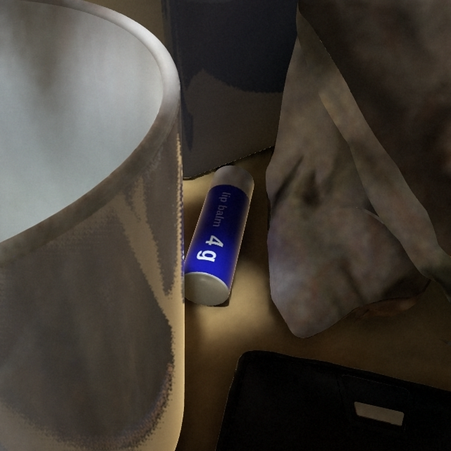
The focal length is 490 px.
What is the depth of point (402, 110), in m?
0.134
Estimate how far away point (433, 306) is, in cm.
20.1
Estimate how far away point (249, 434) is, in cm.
13.5
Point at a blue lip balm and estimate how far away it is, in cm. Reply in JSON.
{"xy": [209, 240], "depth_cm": 19.6}
